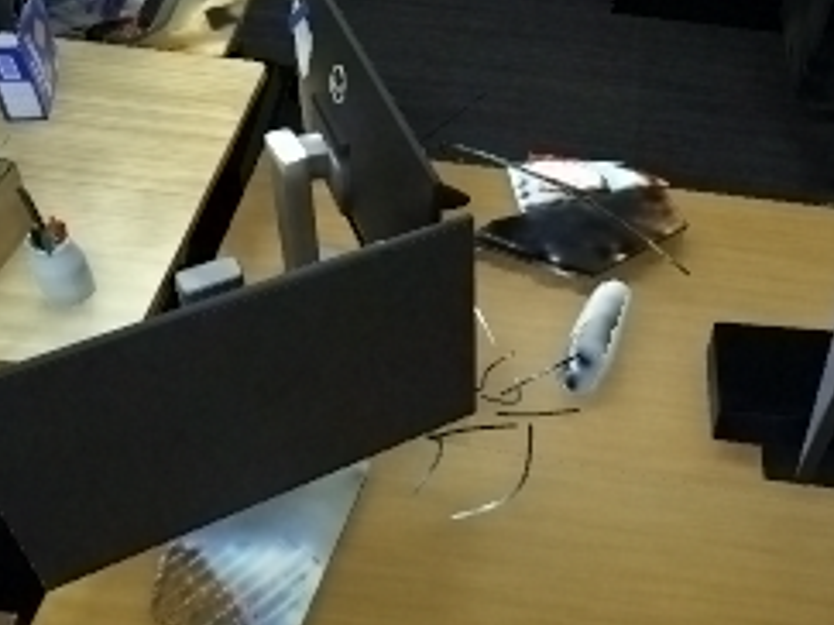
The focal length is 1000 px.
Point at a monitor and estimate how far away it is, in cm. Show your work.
Location: (262, 434)
Opposite edges: (31, 559), (477, 345)
Apparent size = √((477 − 31)² + (559 − 345)²) = 495 px
True size ≈ 52.7 cm
Depth = focal length × true size ÷ apparent size = 1000 × 52.7 ÷ 495 = 106.5 cm
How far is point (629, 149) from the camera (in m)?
2.998
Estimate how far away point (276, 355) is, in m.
1.037
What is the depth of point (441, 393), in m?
1.221
